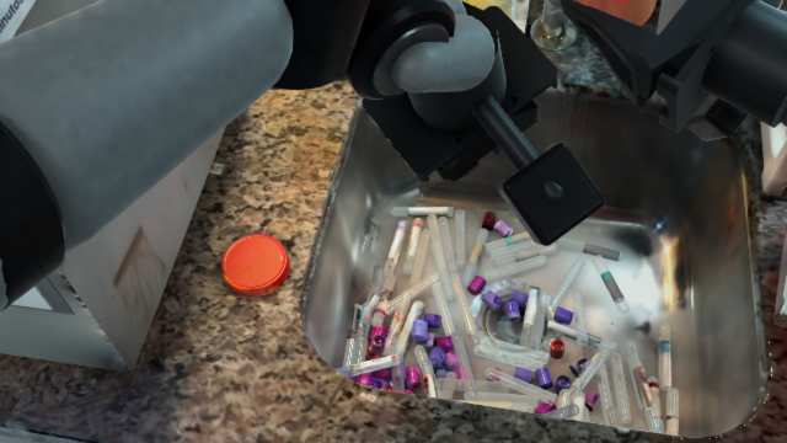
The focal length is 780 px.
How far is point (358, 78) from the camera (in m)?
0.35
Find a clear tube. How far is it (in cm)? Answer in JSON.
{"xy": [461, 257], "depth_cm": 93.2}
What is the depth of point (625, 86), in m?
0.49
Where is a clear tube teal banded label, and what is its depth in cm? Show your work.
Position in the image: (619, 297)
Opposite edges: (595, 256), (626, 313)
Size in the image = sqrt((626 - 595)^2 + (313 - 256)^2) = 65 px
True size ≈ 7.8 cm
Distance = focal length * true size / size in the image = 780 * 7.8 / 65 = 93.6 cm
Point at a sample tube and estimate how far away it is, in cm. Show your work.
Position in the image: (665, 346)
Opposite edges: (665, 322), (665, 390)
Size in the image = 390 - 322 = 68 px
True size ≈ 7.5 cm
Distance = focal length * true size / size in the image = 780 * 7.5 / 68 = 86.0 cm
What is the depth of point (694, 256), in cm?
88.8
